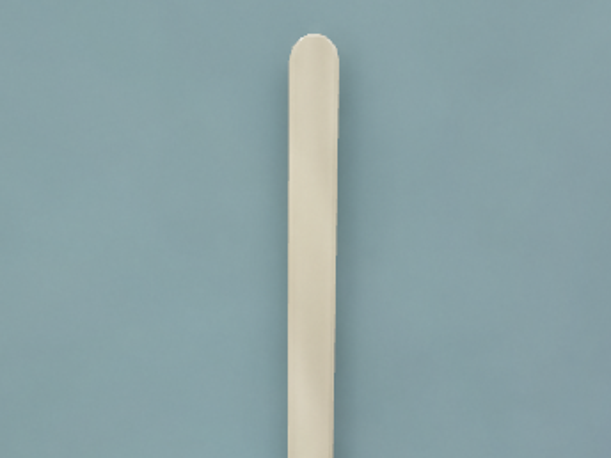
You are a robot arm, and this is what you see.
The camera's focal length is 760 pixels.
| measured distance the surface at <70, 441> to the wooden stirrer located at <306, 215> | 1.7 inches. |
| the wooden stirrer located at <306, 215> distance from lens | 3.8 inches. |
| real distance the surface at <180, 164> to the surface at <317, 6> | 1.0 inches. |
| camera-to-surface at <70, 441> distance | 3.9 inches. |
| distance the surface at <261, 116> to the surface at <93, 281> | 1.2 inches. |
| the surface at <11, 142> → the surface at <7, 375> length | 1.2 inches. |
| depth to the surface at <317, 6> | 3.8 inches. |
